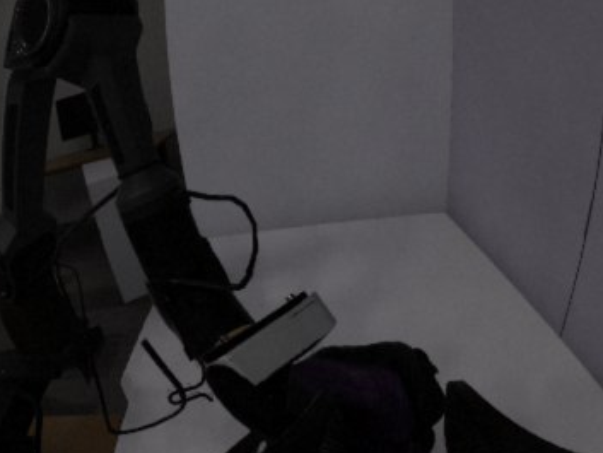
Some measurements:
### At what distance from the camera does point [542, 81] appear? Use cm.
41.7 cm

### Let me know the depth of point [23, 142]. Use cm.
30.3 cm

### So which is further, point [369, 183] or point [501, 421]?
Point [369, 183]

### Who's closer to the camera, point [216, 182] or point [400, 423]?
Point [400, 423]

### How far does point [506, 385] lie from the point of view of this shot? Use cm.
36.4 cm

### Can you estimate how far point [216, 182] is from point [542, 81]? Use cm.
62.4 cm

